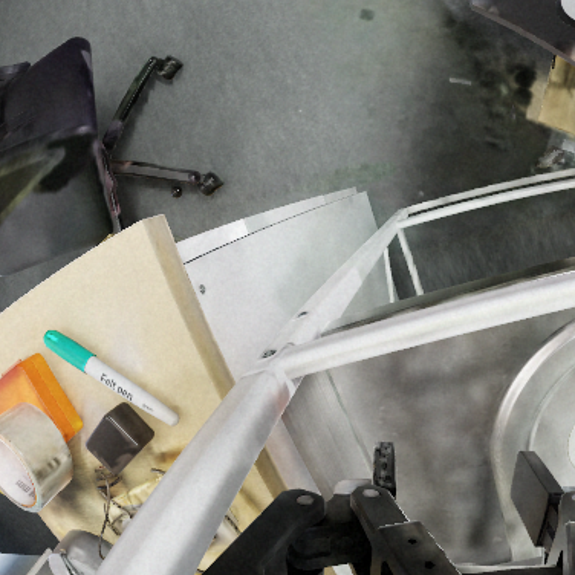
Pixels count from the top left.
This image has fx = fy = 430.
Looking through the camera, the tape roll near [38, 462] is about 31 centimetres away.
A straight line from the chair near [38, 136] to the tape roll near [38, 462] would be 83 centimetres long.
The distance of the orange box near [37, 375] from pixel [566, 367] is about 42 centimetres.
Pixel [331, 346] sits 21 centimetres from the camera.
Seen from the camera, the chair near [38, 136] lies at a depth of 86 centimetres.
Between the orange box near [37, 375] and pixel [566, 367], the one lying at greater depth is the orange box near [37, 375].
